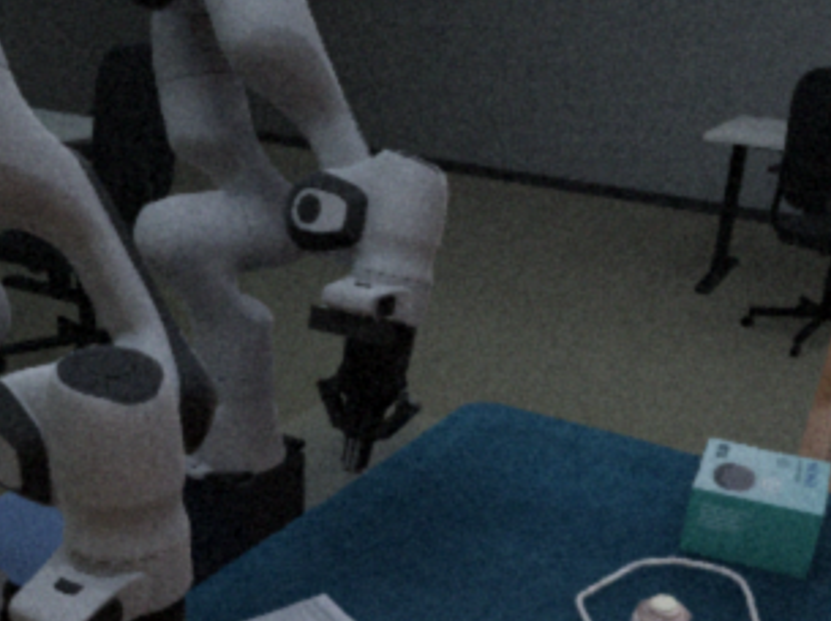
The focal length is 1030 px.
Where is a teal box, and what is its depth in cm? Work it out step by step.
Pixel: (769, 488)
Endpoints: (689, 494), (822, 521)
Size in the image = √((822 − 689)² + (521 − 494)²) = 136 px
Real size ≈ 16.3 cm
Distance from the camera = focal length × real size ÷ size in the image = 1030 × 16.3 ÷ 136 = 123.4 cm
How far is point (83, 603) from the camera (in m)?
0.700
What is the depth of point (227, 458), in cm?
146.1
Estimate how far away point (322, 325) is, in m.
1.082
